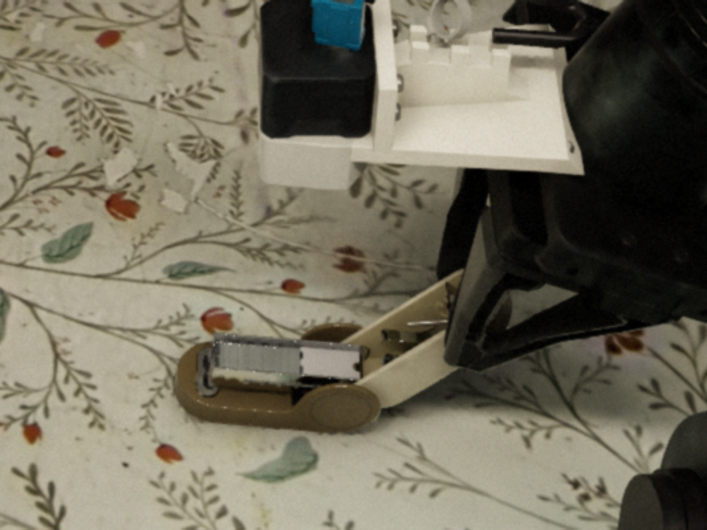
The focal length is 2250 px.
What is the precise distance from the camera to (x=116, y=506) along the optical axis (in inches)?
28.03

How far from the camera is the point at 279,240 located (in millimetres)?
793

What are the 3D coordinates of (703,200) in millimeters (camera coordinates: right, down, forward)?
(100, -18, 640)

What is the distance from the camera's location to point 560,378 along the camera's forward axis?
0.780 m

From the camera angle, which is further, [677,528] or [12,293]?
[12,293]

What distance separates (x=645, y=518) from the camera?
583mm

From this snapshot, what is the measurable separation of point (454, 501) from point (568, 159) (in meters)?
0.163

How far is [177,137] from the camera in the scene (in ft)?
2.668

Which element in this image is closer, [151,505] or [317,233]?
[151,505]

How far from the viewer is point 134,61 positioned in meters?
0.832

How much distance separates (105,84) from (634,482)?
0.309m

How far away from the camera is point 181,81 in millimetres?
830

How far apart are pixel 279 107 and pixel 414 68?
1.55 inches

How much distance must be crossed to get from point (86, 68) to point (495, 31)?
0.248 meters

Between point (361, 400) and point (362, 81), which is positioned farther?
point (361, 400)

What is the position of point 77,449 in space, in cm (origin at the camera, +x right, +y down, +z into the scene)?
(-8.9, 5.9, 72.2)

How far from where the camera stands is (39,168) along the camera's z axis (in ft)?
2.594
